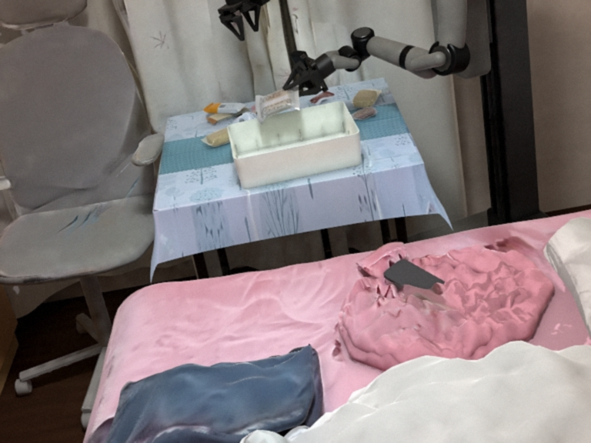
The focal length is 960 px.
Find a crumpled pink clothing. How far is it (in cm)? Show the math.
Pixel: (455, 314)
Edge pixels: (341, 305), (543, 309)
Span in pixels = sqrt((543 - 341)**2 + (309 - 305)**2) = 202 px
True span ~ 41.1 cm
Distance from the camera = focal length * true span / span in pixels = 960 * 41.1 / 202 = 195.3 cm
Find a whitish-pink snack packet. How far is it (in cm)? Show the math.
Pixel: (267, 108)
Edge pixels: (255, 110), (299, 99)
Span in pixels = sqrt((299 - 255)**2 + (110 - 99)**2) = 45 px
True span ~ 12.2 cm
Distance from the camera = focal length * true span / span in pixels = 960 * 12.2 / 45 = 260.3 cm
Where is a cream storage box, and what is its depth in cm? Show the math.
Pixel: (306, 130)
Edge pixels: (233, 157), (359, 130)
Span in pixels = sqrt((359 - 233)**2 + (157 - 130)**2) = 129 px
True span ~ 34.5 cm
Distance from the camera = focal length * true span / span in pixels = 960 * 34.5 / 129 = 256.7 cm
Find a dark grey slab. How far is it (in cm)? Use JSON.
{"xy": [402, 269], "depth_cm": 214.1}
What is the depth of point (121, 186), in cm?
302.2
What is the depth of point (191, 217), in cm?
241.6
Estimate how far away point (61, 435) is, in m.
2.814
